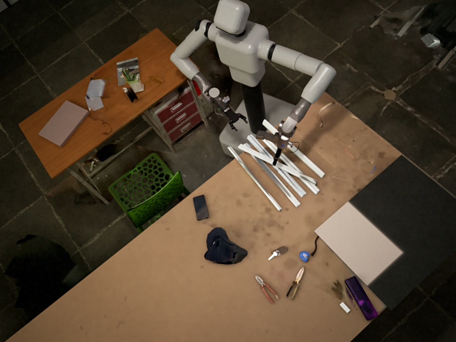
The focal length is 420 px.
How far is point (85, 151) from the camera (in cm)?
271.0
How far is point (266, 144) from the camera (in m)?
2.467
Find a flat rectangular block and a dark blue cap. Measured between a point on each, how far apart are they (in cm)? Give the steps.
Flat rectangular block: pixel (62, 132), depth ≈ 278.3 cm
Dark blue cap: pixel (234, 255), depth ≈ 216.5 cm
Offset in the image plane ≈ 132.2 cm
Depth offset = 278.3 - 216.5 = 61.8 cm
Distance = sqrt(offset in the image plane^2 + depth offset^2) = sqrt(132.2^2 + 61.8^2) = 145.9 cm
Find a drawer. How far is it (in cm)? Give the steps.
Position in the image: (161, 116)
Edge pixels: (159, 118), (191, 94)
Size in pixels = sqrt((191 - 159)^2 + (118 - 94)^2) = 40 px
Real size ≈ 29.5 cm
Distance from the camera = focal length * real size / size in pixels = 420 * 29.5 / 40 = 309.8 cm
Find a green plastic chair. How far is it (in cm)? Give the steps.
Position in the image: (150, 209)
Edge pixels: (123, 210), (173, 172)
Size in pixels = sqrt((173 - 123)^2 + (210 - 172)^2) = 63 px
Real size ≈ 41.4 cm
Distance from the camera = focal length * real size / size in pixels = 420 * 41.4 / 63 = 276.0 cm
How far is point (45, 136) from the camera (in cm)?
279.1
